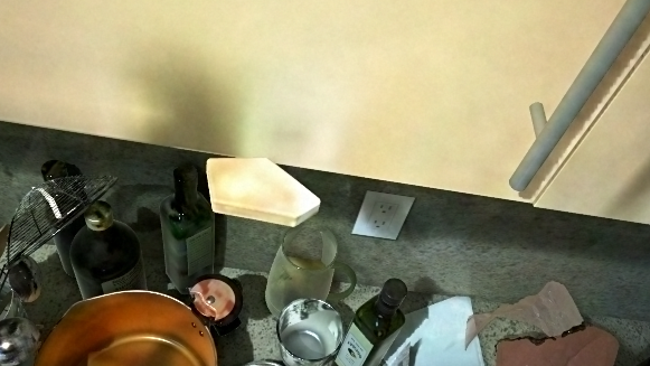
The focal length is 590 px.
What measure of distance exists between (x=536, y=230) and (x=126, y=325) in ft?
2.069

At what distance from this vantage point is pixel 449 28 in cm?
31.2

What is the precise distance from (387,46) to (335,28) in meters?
0.031

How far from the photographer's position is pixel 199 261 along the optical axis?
3.003 feet

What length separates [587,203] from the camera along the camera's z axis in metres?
0.418

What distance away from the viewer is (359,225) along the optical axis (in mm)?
903

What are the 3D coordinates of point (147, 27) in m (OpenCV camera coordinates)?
(-0.096, -0.084, 0.324)

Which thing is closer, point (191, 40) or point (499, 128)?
point (191, 40)

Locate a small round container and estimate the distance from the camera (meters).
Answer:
(310, 327), 0.961 meters

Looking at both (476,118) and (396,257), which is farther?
(396,257)

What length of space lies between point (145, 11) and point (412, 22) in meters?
0.140

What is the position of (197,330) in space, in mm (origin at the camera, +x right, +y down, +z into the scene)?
(-180, 209, 845)

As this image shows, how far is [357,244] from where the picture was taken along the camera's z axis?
94.3 centimetres

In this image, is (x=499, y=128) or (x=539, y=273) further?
(x=539, y=273)

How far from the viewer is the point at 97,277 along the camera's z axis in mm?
795

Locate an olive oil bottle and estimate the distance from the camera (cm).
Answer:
[376, 316], 76.7 cm

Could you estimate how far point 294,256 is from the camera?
3.221 ft

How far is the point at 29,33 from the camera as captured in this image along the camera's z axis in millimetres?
332

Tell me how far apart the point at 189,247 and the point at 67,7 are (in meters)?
0.582

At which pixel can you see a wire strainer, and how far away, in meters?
(88, 205), 0.639 meters
